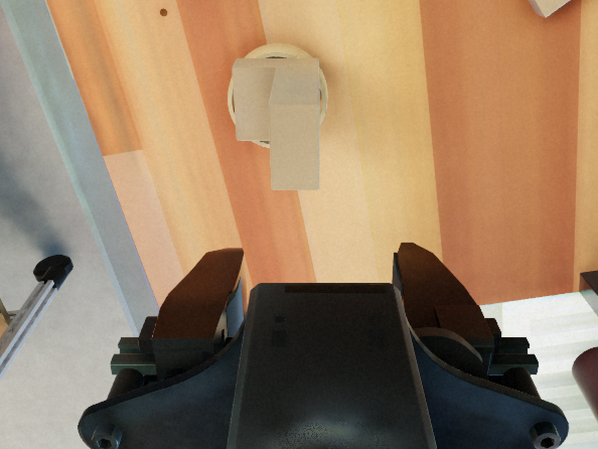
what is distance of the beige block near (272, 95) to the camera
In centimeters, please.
18.6 cm.
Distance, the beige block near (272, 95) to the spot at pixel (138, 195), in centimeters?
11.1 cm.
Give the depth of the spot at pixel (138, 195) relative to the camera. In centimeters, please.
27.4 cm.
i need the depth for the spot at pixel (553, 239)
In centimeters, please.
27.9 cm.
